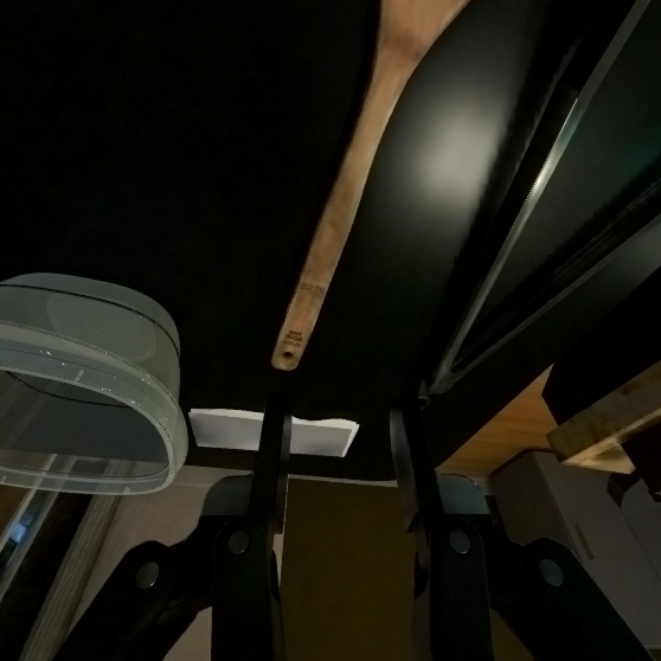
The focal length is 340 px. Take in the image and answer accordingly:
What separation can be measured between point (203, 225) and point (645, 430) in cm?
34.6

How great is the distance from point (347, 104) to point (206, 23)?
0.063 meters

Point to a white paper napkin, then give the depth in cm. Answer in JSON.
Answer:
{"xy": [238, 424], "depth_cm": 34.5}

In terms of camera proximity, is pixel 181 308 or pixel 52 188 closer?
pixel 52 188

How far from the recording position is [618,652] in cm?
6.5

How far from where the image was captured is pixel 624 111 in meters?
0.151

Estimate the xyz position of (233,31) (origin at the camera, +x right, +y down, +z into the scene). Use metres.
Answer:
(-0.038, -0.119, 0.130)

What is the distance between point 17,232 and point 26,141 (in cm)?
6.0

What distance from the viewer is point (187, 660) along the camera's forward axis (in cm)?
142.7

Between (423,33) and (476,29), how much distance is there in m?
0.026

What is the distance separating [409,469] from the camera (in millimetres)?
94

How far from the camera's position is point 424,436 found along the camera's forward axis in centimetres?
9.9

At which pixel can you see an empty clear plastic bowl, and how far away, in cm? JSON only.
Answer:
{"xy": [53, 376], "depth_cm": 14.2}

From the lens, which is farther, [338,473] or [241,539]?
[338,473]

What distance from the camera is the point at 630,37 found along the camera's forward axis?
132mm

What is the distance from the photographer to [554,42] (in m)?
0.133

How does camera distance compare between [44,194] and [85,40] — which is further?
[44,194]

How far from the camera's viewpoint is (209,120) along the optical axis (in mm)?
153

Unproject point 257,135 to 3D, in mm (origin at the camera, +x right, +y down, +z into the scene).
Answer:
(-35, -93, 157)
